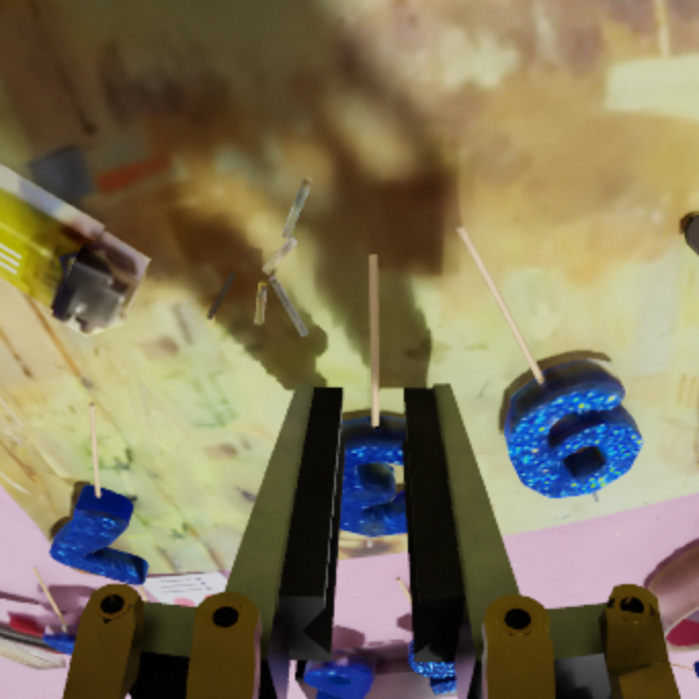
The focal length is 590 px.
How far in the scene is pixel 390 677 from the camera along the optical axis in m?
0.282

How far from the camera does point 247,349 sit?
0.160 m

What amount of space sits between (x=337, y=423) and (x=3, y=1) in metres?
0.126

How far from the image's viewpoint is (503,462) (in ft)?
0.615

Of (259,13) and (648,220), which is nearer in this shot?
(259,13)

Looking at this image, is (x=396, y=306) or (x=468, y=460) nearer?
(x=468, y=460)

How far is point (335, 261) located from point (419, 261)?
2.1 cm

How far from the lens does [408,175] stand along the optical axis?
127 mm

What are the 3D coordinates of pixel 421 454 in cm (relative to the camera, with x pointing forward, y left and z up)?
(12.3, -1.5, -2.2)

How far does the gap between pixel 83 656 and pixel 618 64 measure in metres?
0.147

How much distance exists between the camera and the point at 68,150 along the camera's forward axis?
4.88 inches

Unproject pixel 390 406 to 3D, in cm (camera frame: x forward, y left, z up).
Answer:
(17.2, -1.2, -1.7)

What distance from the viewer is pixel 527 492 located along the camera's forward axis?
198 millimetres

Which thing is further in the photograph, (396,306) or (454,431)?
(396,306)

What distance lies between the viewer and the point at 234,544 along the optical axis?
226 millimetres

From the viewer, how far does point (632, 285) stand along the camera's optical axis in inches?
5.59

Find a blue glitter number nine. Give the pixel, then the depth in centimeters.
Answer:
(548, 464), 17.2 centimeters

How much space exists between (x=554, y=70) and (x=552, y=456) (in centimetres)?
11.2
